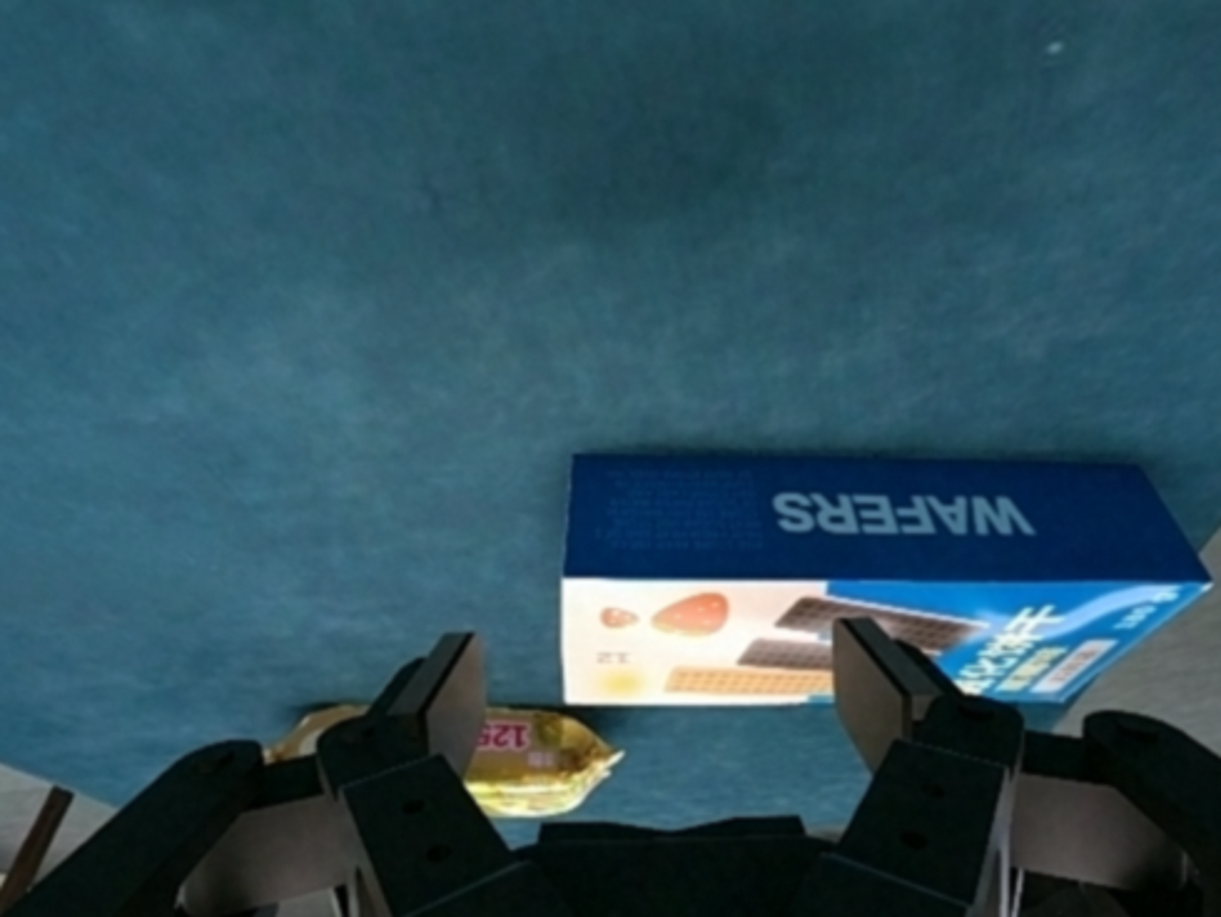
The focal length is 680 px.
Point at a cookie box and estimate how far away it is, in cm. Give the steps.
Pixel: (1005, 596)
Endpoints: (560, 579), (1212, 579)
Size in the image = 1212 - 560 = 652 px
Actual size: about 21.0 cm
Depth = focal length * actual size / size in the image = 680 * 21.0 / 652 = 21.9 cm
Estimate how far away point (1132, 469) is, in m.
0.251
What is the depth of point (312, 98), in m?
0.155
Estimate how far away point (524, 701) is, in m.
0.408
